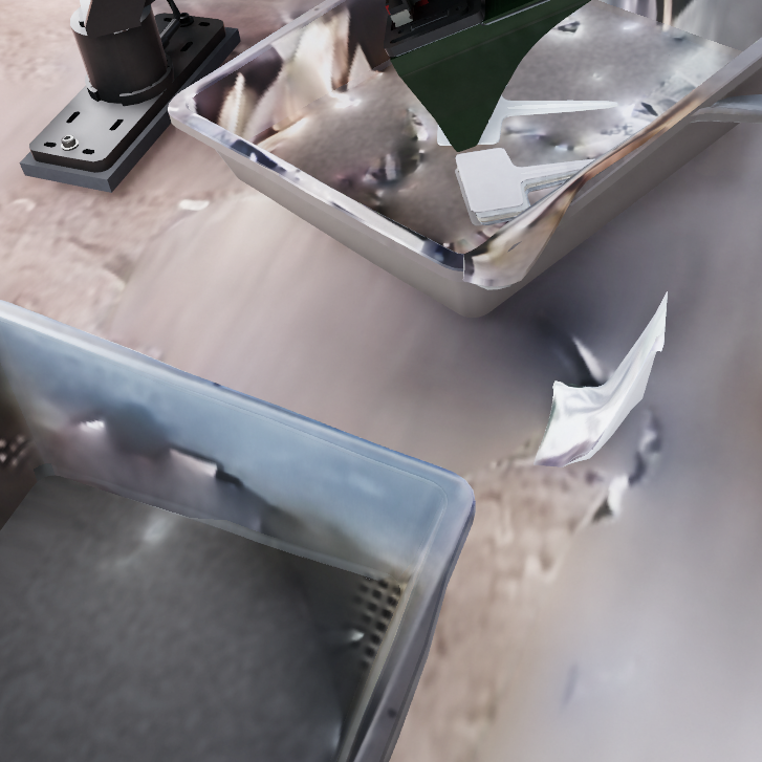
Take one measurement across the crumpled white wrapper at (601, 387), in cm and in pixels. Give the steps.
Actual size ≈ 10.4 cm
Endpoints: (534, 465), (665, 314)
Size in the image = sqrt((665 - 534)^2 + (465 - 314)^2) = 200 px
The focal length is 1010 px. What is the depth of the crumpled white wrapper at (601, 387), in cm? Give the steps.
Distance from the camera = focal length * actual size / size in the image = 1010 * 10.4 / 200 = 52.5 cm
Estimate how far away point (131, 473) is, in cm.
55.0
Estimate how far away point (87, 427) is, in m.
0.55
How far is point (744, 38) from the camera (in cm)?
72.8
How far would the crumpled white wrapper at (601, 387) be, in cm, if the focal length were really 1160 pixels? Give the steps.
Distance from the camera = focal length * actual size / size in the image = 1160 * 10.4 / 200 = 60.3 cm
